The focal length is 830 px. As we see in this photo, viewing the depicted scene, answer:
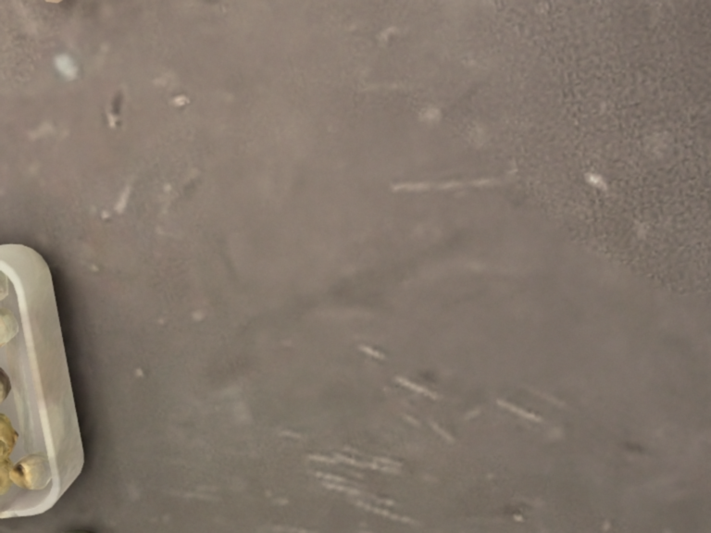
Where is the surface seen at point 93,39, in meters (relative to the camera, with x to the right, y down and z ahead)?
(-0.055, -0.048, 0.174)

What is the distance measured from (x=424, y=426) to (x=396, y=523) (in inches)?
0.99

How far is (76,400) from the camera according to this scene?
19.2cm

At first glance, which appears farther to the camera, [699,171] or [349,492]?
[349,492]

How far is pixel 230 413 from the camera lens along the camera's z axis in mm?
190

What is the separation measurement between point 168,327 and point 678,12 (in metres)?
0.127

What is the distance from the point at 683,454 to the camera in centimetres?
18.6

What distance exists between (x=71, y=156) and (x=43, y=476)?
0.236ft

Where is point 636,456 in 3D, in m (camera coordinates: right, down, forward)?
(0.063, 0.043, 0.186)

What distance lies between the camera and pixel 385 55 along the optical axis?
171 millimetres

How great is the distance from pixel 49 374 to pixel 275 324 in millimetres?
50

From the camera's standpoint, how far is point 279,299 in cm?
18.4

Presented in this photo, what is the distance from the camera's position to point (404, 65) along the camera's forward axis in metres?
0.171

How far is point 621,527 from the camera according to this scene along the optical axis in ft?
0.624

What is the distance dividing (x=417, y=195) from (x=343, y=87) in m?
0.028

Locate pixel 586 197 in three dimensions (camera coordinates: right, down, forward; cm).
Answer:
(4.9, -1.5, 17.5)

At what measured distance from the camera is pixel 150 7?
172 mm

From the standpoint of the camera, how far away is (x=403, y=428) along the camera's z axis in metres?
0.188

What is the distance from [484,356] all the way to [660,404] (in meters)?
0.040
